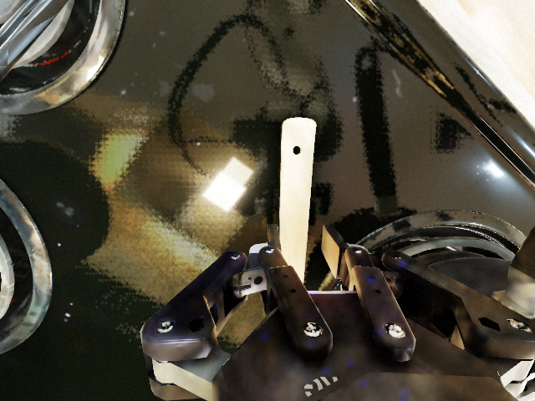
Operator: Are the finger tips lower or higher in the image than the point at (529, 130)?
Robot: lower
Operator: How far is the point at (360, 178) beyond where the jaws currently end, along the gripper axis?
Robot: 2.4 cm
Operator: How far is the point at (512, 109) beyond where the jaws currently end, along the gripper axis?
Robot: 1.9 cm
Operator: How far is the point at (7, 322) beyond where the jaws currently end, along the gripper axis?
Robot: 2.7 cm
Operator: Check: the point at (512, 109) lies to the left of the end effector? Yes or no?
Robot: no
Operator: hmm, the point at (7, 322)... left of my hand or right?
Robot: left
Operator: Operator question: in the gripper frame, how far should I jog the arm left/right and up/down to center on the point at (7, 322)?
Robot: 28.0 cm left, then 10.5 cm down
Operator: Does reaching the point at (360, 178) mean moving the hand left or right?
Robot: right
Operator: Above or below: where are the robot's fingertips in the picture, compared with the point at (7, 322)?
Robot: above
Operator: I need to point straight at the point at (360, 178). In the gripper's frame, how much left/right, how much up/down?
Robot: 5.2 cm right, then 4.0 cm up
